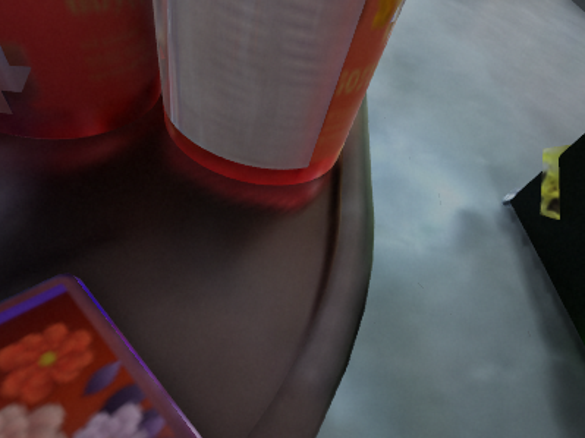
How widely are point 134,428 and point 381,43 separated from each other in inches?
7.55

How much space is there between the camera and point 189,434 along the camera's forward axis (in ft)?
0.378

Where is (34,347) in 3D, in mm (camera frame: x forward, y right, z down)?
(123, -91, 49)

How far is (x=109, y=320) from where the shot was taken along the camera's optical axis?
0.138 m

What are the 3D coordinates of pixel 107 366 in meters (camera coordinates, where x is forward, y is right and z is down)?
(0.123, -0.066, 0.057)

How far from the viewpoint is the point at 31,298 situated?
0.438 ft

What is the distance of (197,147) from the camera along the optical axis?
0.636ft

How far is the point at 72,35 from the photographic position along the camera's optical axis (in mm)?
160

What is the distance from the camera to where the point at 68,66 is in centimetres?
16.8

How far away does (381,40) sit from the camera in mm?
163

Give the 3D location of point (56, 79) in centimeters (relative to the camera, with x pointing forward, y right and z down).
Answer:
(16.9, -10.8, -6.2)

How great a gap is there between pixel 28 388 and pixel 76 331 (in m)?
0.022

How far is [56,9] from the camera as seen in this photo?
0.494 ft

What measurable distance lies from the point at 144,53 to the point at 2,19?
0.204 ft

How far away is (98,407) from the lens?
0.375 feet
